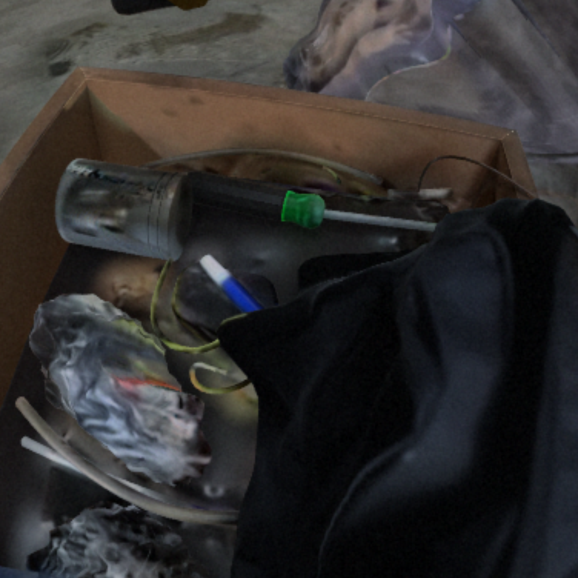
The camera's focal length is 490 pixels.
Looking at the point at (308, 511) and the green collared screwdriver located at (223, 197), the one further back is the green collared screwdriver located at (223, 197).
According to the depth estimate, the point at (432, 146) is 32.9 centimetres from the camera.
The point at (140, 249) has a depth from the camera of 29.2 centimetres.
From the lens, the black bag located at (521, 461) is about 12.0 centimetres away.
